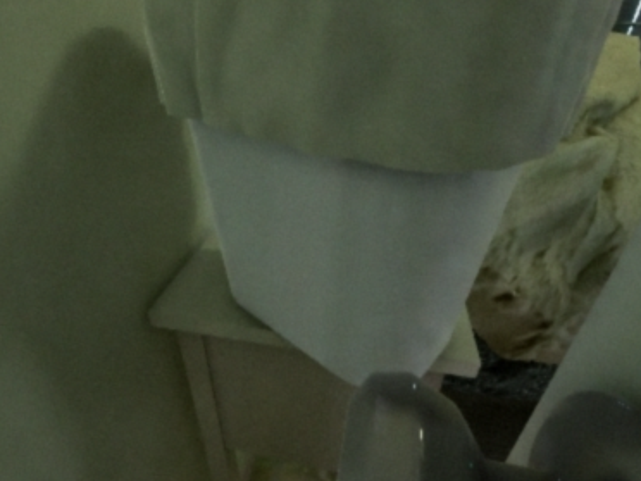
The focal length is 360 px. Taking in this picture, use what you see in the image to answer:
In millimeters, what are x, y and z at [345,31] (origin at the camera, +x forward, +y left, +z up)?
(139, -8, 80)

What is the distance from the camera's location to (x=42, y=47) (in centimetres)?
20.5

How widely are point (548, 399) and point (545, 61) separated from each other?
4.51 inches

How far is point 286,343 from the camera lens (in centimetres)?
33.3

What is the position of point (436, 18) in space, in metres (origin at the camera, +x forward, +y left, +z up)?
(0.125, -0.038, 0.075)

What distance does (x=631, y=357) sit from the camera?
0.088 meters

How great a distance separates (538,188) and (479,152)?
0.471 metres

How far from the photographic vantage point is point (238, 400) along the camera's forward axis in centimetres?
43.7

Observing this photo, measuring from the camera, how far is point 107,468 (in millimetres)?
314

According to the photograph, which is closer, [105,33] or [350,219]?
[350,219]

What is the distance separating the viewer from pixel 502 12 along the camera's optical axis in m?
0.124

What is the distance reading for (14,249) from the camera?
0.201m

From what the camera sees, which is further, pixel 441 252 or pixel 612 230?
pixel 612 230

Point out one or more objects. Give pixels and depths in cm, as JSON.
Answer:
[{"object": "white bin", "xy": [381, 99], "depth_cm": 14.8}]

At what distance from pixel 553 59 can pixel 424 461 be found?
145mm

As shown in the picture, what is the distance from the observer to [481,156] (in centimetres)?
15.2

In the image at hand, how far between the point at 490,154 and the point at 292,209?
116 millimetres

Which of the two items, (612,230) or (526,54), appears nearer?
(526,54)
